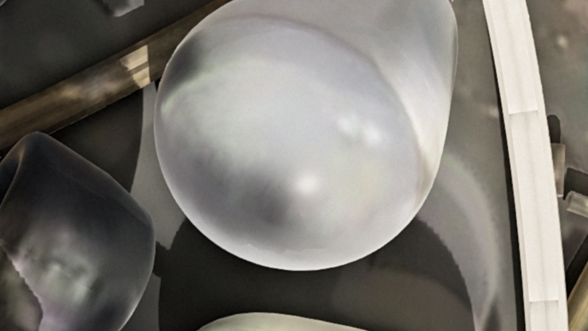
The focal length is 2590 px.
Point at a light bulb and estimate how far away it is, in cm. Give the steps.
Position in the image: (330, 46)
Edges: (169, 188), (457, 54)
Apparent size = sqrt((457 - 169)^2 + (188 - 54)^2) = 318 px
Real size ≈ 6.0 cm
Depth = focal length * real size / apparent size = 2590 * 6.0 / 318 = 48.9 cm
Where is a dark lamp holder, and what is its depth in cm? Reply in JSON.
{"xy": [53, 270], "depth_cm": 44.8}
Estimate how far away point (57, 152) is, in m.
0.46
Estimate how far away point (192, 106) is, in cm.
46.1
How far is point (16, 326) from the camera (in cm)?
45.2
